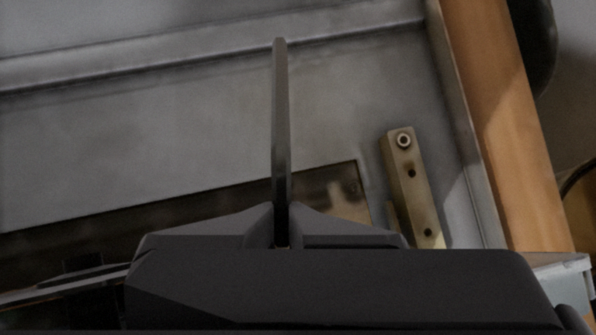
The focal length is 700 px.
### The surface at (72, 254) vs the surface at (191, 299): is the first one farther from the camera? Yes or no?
Yes.

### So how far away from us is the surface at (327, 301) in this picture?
115 mm.

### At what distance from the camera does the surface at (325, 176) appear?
476 mm.

